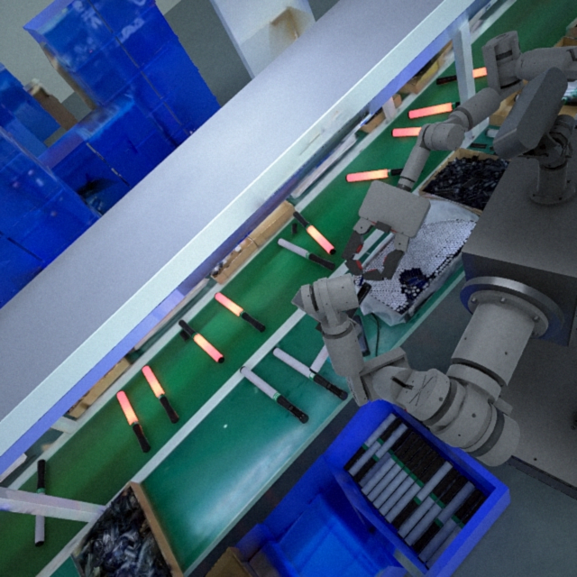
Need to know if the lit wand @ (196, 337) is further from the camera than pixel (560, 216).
yes

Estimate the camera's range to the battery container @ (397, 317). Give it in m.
1.28 meters

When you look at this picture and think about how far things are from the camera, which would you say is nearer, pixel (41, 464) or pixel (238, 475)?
pixel (238, 475)

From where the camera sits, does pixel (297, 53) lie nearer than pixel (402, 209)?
no

